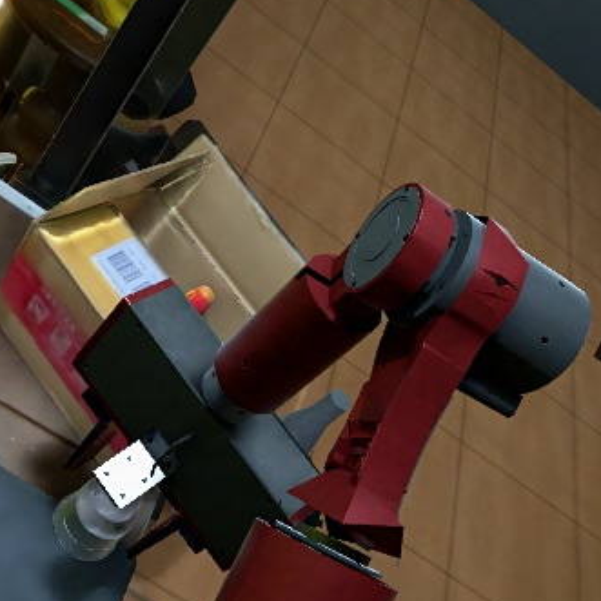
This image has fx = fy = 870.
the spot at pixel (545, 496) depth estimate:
228 cm
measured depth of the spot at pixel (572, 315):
41 cm
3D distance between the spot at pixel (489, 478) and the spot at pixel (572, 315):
185 cm
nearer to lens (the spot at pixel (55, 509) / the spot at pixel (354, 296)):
the spot at pixel (354, 296)
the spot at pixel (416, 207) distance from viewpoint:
39 cm
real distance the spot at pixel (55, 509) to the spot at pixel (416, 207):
36 cm
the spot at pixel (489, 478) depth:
218 cm
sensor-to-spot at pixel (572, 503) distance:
233 cm
